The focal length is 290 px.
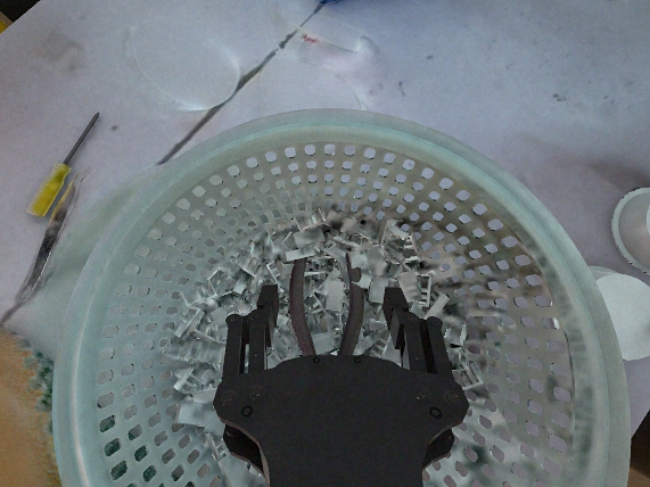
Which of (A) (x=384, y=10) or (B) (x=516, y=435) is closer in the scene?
(B) (x=516, y=435)

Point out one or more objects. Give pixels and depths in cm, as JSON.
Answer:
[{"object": "clip", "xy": [373, 257], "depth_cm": 20.5}, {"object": "small yellow screwdriver", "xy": [49, 191], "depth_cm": 22.5}, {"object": "pale green basket", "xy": [589, 409], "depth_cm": 13.6}, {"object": "dark curved rod", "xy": [299, 314], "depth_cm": 19.5}]

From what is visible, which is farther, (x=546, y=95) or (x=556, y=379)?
(x=546, y=95)

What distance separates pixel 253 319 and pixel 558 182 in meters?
0.268

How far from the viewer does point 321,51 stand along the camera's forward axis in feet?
0.862

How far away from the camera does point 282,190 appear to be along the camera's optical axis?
187mm

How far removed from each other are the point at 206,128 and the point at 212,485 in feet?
0.898

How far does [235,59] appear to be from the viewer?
258 millimetres

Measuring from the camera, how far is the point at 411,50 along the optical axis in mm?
266

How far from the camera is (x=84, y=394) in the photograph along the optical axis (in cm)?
13.2

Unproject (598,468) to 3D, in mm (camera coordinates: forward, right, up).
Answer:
(130, 115, -95)

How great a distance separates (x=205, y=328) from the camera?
19.1cm

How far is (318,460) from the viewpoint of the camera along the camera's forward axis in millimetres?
88

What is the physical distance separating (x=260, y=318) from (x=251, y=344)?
0.016 m

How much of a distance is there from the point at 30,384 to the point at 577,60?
0.495m

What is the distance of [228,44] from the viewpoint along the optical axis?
0.854ft

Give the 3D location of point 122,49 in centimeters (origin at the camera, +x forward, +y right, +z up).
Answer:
(25.5, -18.2, 17.4)

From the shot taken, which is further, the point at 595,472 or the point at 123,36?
the point at 123,36
